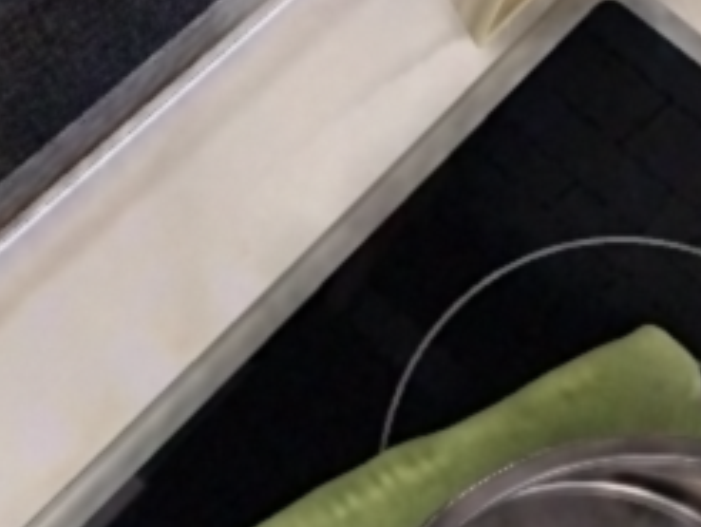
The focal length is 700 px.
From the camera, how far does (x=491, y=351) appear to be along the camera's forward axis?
5.52 inches

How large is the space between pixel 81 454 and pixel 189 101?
0.250 feet

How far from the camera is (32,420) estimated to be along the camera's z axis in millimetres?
131

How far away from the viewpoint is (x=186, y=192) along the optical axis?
0.479ft

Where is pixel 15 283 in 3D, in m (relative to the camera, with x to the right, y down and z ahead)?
(-0.068, 0.004, 0.137)

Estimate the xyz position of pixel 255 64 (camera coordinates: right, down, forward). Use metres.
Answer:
(-0.021, -0.044, 0.155)

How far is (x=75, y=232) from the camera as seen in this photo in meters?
0.14

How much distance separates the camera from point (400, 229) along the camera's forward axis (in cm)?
14.5

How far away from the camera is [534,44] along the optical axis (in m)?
0.16

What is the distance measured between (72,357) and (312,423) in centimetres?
4.9

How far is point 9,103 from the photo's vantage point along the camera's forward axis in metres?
0.33

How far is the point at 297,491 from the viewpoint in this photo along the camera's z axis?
13.0 centimetres

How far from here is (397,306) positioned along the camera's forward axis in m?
0.14

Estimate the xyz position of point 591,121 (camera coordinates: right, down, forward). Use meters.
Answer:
(0.052, -0.031, 0.155)
